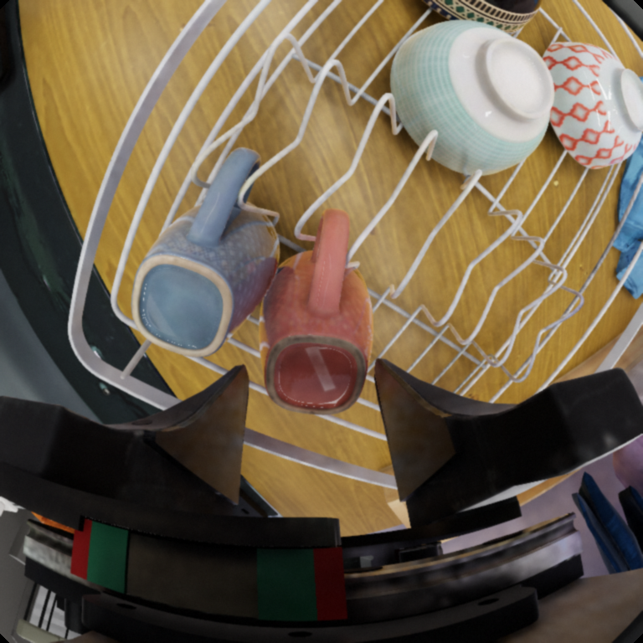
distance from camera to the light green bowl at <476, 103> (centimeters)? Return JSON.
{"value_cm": 11.6}
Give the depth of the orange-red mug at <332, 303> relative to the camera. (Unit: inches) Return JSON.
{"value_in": 5.2}
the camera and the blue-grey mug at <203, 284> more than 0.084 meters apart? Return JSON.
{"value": true}
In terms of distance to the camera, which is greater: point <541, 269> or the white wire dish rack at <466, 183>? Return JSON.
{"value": "point <541, 269>"}
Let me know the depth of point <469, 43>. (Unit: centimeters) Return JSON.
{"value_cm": 10.1}
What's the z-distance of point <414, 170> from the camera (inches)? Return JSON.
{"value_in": 7.9}
